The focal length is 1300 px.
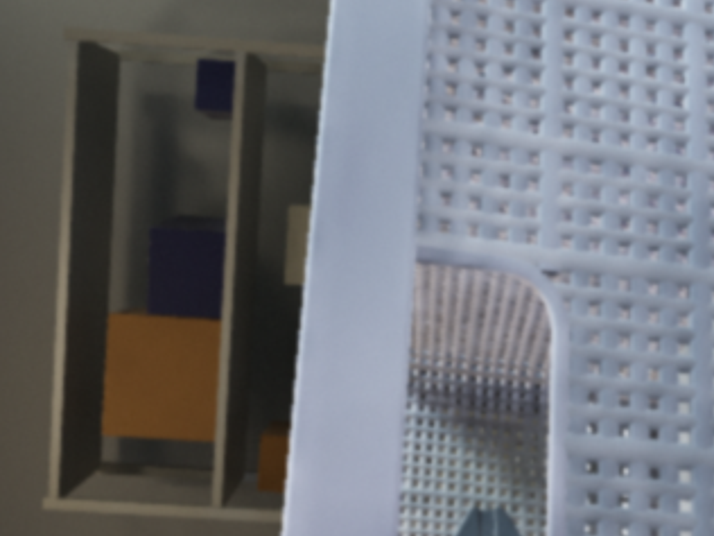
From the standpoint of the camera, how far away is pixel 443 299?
1.584ft

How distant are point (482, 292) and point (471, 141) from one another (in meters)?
0.241

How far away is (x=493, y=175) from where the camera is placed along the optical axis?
23.0 centimetres

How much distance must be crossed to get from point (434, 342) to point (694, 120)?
304 millimetres

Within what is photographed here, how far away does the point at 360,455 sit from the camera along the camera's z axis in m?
0.209

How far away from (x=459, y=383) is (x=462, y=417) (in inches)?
0.57

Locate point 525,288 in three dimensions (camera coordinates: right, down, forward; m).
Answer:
(0.060, 0.007, 0.458)

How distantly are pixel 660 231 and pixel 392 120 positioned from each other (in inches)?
2.03

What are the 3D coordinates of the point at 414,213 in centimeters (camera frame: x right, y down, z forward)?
(1.0, -0.9, 22.5)

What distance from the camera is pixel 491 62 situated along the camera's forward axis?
23.9 centimetres

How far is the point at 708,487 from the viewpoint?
0.689 ft

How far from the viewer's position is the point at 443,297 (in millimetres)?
479

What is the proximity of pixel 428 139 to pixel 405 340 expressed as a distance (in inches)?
1.52

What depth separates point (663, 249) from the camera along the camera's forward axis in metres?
0.226

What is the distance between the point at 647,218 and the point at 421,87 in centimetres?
4.7

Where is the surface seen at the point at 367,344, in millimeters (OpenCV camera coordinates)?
(2, 13, 216)

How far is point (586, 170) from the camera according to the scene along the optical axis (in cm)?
23.1

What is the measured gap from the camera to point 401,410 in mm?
212
